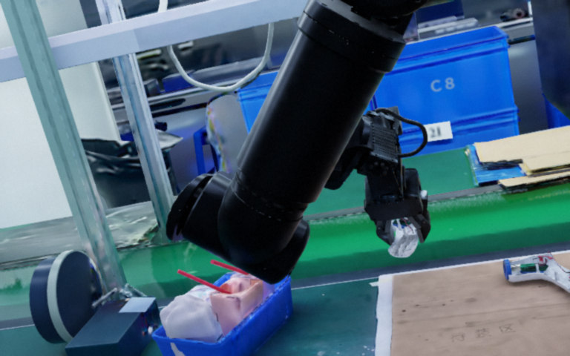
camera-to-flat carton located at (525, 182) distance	1.407 m
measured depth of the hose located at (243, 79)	1.447 m
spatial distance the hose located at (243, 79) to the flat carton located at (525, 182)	0.619 m
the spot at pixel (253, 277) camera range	1.038 m
